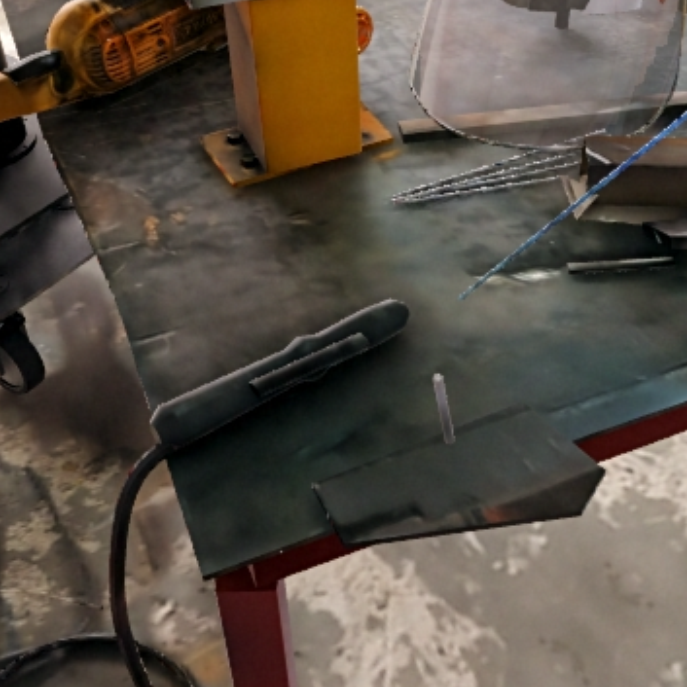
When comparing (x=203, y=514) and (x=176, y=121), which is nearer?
(x=203, y=514)

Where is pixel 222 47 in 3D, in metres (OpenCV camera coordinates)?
(-0.141, -0.349, 1.252)

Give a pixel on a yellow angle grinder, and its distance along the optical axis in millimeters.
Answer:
[113, 34], 1118 millimeters

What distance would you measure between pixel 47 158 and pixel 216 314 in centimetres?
119.8

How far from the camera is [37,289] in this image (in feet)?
6.343

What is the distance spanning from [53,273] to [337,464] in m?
1.315

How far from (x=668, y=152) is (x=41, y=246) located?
1363 mm

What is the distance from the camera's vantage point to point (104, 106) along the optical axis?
45.70 inches

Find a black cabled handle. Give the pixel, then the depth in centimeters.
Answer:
[322, 355], 81.4 centimeters

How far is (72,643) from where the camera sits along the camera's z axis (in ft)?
5.566

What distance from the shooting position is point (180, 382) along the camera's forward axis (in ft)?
2.771

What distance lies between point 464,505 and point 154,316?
32.5 cm

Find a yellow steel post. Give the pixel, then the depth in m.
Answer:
[325,113], 1.019 m

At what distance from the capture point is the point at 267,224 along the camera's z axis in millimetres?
992

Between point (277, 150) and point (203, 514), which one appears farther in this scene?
point (277, 150)

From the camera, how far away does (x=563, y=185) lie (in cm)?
102.1

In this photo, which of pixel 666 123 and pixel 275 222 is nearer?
pixel 275 222

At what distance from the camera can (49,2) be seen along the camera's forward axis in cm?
135.1

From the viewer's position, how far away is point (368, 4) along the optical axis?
1.327 metres

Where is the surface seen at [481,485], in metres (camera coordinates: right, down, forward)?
(0.098, 0.101, 0.745)
